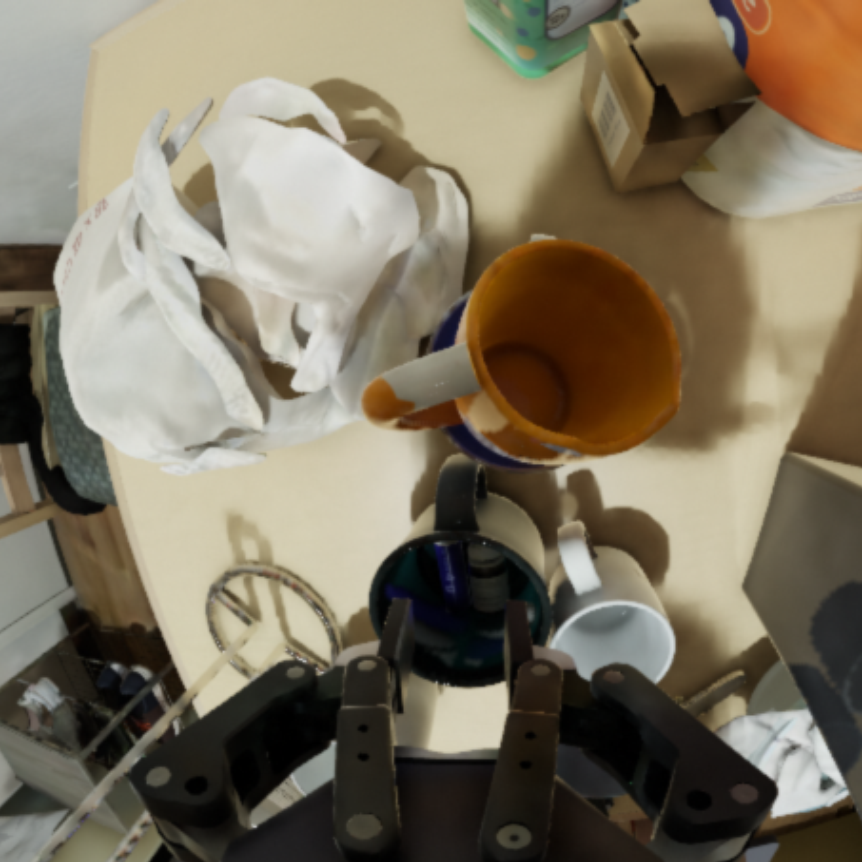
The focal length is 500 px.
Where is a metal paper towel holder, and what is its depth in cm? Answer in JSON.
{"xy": [210, 617], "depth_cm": 39.2}
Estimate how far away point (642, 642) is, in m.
0.314
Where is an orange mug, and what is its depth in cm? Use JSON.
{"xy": [533, 389], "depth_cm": 25.9}
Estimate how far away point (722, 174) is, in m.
0.232
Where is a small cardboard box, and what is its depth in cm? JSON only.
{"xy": [657, 117], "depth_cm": 18.9}
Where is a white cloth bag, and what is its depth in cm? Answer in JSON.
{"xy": [356, 297], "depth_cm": 24.7}
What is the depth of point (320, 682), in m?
0.123
